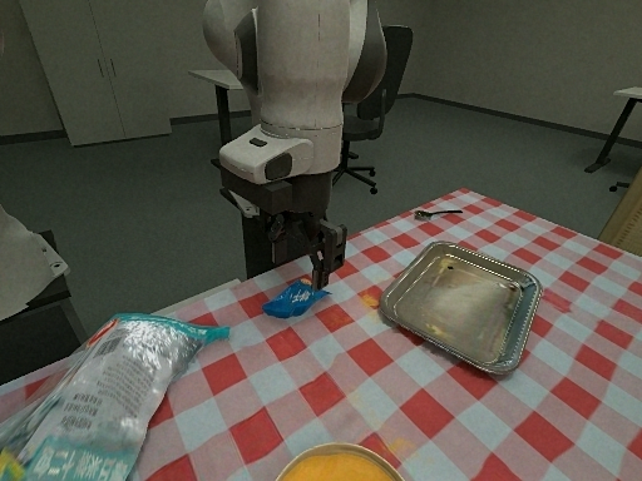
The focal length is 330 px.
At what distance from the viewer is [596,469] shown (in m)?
0.327

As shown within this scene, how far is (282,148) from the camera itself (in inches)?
12.18

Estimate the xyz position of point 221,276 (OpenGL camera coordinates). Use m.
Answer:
(-0.507, -0.182, -1.670)

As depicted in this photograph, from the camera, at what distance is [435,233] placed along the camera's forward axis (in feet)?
2.271

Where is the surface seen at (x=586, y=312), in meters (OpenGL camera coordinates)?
(0.416, -0.113, -0.516)

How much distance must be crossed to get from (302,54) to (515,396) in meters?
0.436

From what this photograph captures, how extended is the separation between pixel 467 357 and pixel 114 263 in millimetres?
1805

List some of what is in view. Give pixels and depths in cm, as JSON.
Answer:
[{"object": "silver metal tray", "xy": [498, 303], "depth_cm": 52.0}, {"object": "blue snack packet", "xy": [287, 305], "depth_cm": 46.7}]

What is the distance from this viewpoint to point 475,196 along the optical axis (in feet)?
2.835

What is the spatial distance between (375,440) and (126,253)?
1.829 m

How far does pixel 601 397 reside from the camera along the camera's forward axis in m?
0.394

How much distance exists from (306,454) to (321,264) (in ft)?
0.652

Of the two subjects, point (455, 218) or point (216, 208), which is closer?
point (455, 218)

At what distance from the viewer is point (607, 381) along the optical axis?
413 millimetres

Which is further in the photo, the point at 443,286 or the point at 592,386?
the point at 443,286

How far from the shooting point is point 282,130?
31.8 cm

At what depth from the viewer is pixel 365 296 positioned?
51.9 cm

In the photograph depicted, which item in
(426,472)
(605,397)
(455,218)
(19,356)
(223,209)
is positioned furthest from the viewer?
(223,209)
